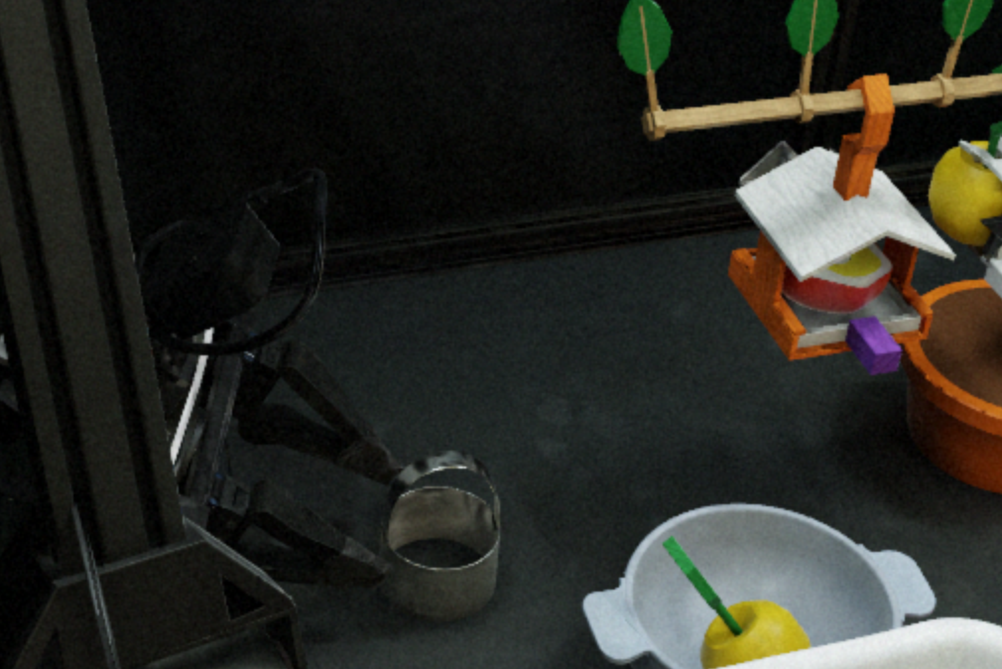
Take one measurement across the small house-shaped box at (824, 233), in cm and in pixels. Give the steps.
True size ≈ 9.2 cm
Endpoints: (728, 271), (908, 202)
Size in pixels = √((908 - 728)² + (271 - 202)²) = 193 px
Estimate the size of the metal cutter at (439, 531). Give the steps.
True size ≈ 8.1 cm
Endpoints: (439, 452), (439, 621)
Size in pixels = 621 - 452 = 169 px
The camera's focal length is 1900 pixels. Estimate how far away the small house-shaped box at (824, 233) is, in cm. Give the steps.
Depth = focal length · true size / size in pixels = 1900 · 9.2 / 193 = 90.6 cm
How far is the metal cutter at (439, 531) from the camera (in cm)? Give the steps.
Depth = focal length · true size / size in pixels = 1900 · 8.1 / 169 = 91.1 cm
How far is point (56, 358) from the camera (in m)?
0.574
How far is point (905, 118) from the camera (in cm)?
117.1
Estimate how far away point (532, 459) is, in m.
0.968
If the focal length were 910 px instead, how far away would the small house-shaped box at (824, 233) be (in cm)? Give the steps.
Depth = focal length · true size / size in pixels = 910 · 9.2 / 193 = 43.4 cm
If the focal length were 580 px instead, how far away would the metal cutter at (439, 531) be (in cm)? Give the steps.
Depth = focal length · true size / size in pixels = 580 · 8.1 / 169 = 27.8 cm
